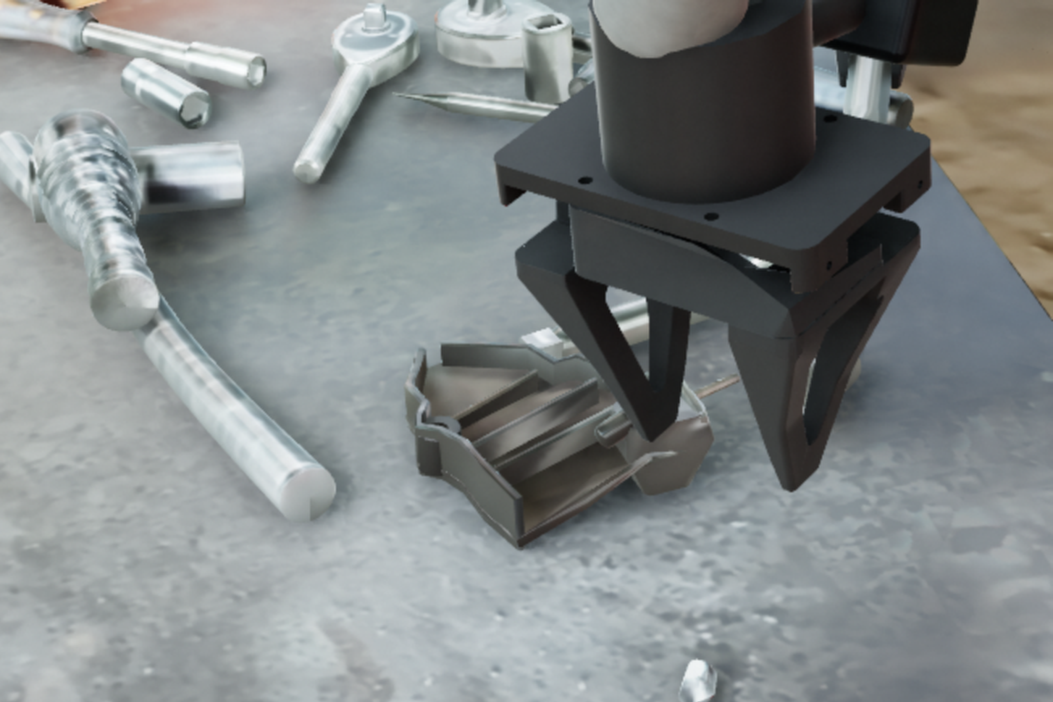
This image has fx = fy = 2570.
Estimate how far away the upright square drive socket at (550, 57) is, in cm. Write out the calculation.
True size ~ 2.3 cm
Edges: (521, 59), (571, 56)
Size in the image = sqrt((571 - 521)**2 + (59 - 56)**2) = 50 px
Distance = focal length * true size / size in the image = 2570 * 2.3 / 50 = 118.2 cm
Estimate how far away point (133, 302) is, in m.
0.995
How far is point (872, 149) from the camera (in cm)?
67.5
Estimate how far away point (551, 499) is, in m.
0.905
